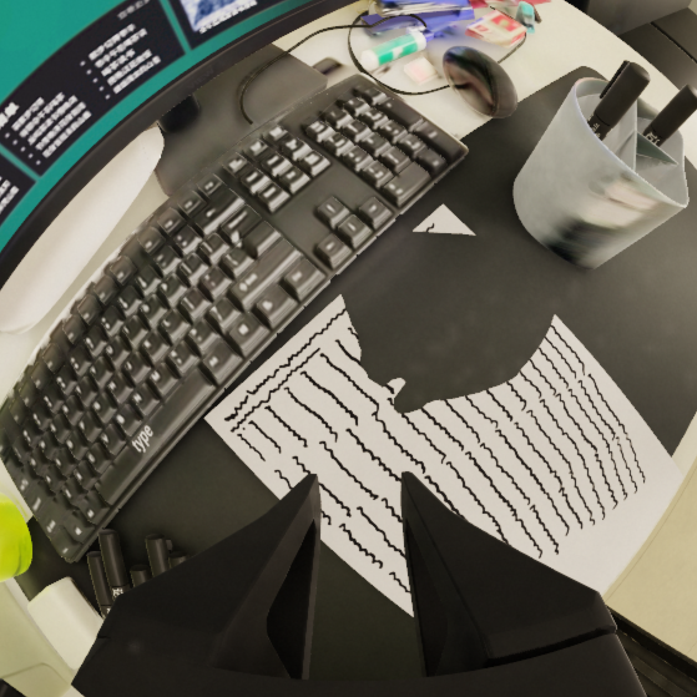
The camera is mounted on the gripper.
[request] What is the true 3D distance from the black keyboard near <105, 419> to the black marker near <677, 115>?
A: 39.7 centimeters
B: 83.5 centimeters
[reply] A
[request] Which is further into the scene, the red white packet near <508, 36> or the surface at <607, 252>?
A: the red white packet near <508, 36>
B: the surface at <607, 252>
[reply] A
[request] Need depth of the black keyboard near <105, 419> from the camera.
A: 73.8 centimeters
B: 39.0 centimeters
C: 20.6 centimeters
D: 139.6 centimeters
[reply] C
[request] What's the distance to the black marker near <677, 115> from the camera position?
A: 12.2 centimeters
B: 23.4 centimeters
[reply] A
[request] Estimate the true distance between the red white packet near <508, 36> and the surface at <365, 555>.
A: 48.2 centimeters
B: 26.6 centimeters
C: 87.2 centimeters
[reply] A
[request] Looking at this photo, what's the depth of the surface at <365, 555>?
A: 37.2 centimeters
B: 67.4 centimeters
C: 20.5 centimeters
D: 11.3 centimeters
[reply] C
